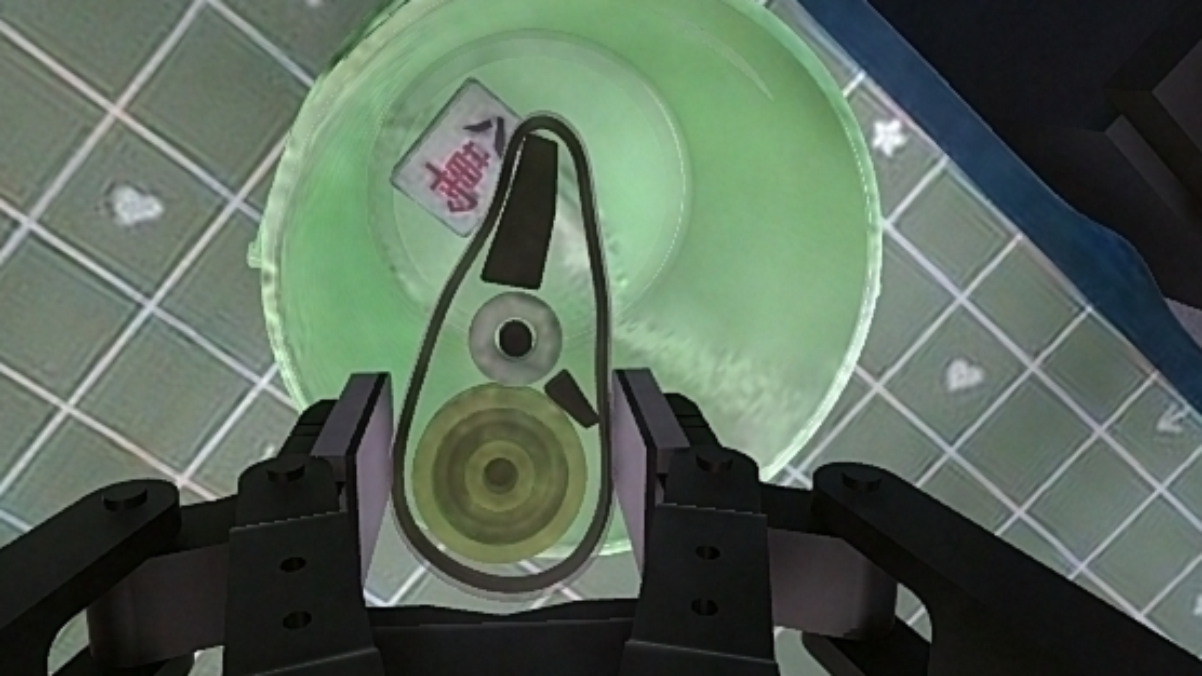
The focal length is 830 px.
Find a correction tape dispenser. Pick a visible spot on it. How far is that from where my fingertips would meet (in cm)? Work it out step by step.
Where the fingertips would meet: pixel (503, 430), depth ≈ 15.3 cm
Correction tape dispenser: pixel (511, 338), depth ≈ 15.2 cm
Forward = object depth − fingertip depth = 15.2 − 15.3 = -0.1 cm
Right of the fingertips ≈ 0.1 cm
Down from the fingertips ≈ -1.7 cm
Straight-line distance = √(forward² + right² + down²) = √((-0.1)² + 0.1² + (-1.7)²) = 1.7 cm
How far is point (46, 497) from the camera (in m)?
0.306
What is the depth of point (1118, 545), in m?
0.381
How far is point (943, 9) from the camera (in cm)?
51.4
